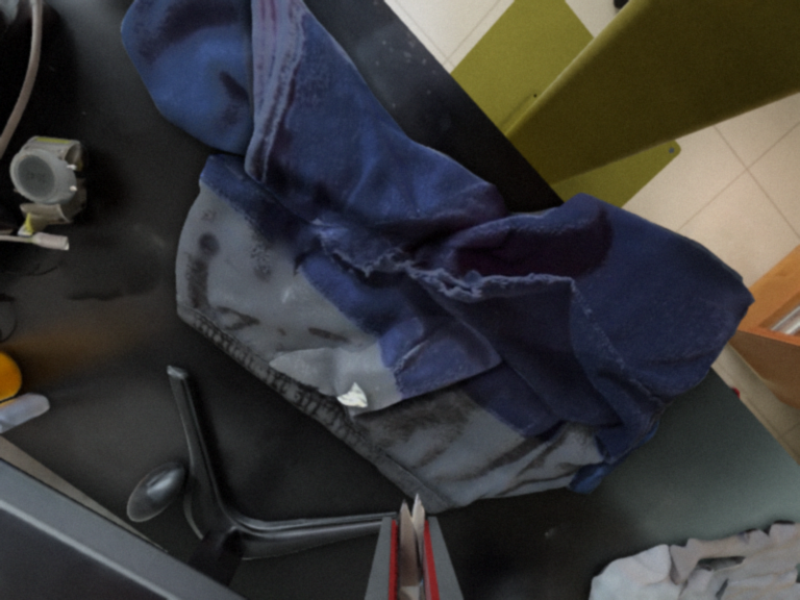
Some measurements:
The lateral move that lines the hand up with the round grey-white disc is 0.279 m to the left.
The axial distance from the jaws to the round grey-white disc is 0.044 m.
On the wrist cam picture, the round grey-white disc is away from where the fingers aim, vertically, by 0.226 m up.
